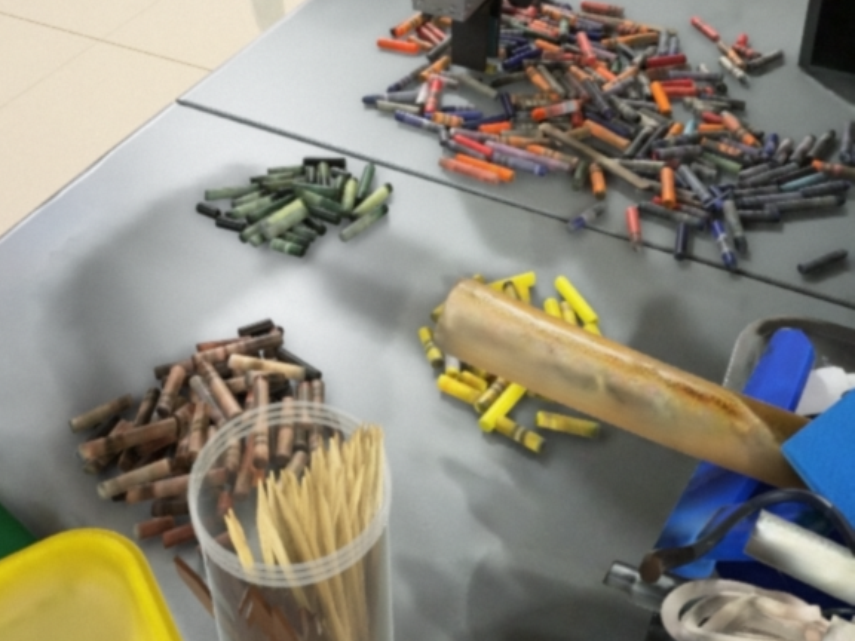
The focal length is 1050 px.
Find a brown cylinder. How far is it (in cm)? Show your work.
Position in the image: (585, 382)
Opposite edges: (616, 425), (645, 354)
Apparent size = √((645 − 616)² + (425 − 354)²) = 77 px
Real size ≈ 3.5 cm
Distance from the camera = focal length × real size / apparent size = 1050 × 3.5 / 77 = 47.7 cm
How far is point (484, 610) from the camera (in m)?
0.50
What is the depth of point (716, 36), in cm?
91.2
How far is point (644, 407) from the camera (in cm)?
46.7
